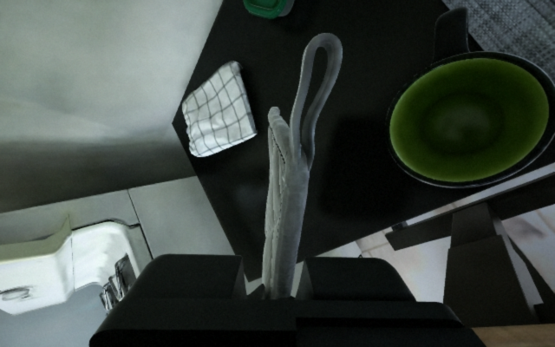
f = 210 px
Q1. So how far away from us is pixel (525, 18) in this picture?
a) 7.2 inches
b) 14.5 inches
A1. a

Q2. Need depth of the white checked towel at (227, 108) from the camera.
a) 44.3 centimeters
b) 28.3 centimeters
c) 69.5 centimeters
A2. a

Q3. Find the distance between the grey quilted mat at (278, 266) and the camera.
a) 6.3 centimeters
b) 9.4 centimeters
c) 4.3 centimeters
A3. b

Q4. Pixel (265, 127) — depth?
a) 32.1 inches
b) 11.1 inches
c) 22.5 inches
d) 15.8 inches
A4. d

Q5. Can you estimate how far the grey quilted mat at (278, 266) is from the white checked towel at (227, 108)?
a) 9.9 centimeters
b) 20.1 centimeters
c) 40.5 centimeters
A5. c

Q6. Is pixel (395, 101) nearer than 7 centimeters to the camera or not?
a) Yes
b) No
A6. b

